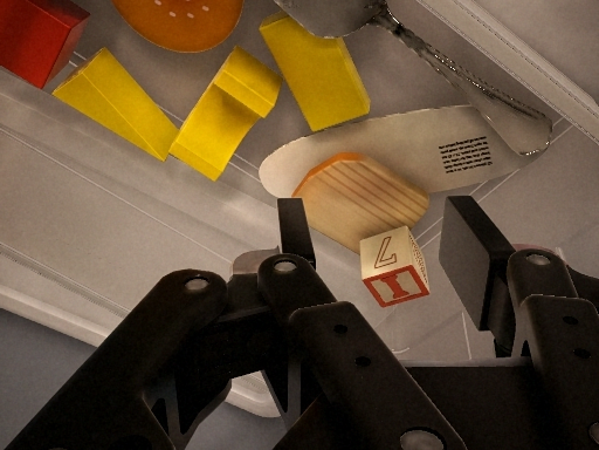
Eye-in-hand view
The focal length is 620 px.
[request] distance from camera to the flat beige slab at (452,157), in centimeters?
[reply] about 32.8 cm
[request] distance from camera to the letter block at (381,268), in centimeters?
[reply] about 34.1 cm
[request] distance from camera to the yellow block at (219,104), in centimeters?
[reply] about 31.6 cm
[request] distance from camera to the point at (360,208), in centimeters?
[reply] about 35.0 cm
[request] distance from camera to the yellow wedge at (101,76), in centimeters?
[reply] about 30.8 cm
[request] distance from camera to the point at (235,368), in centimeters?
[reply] about 12.7 cm
